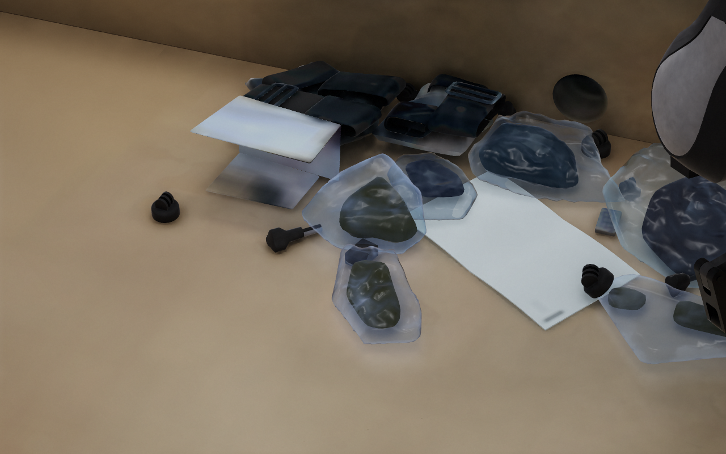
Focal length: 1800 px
Is the separation between the large clear bag at 536,169 and the camera under 0.89 m? (yes/no) no
So how far away from us is the point at 512,372 in this picture? 1.47 m
Depth comparison between the point at 655,403 and the black strap at 432,112: which is farther? the black strap at 432,112
How far away from the viewer does the point at 94,323 sit? 1.52 m
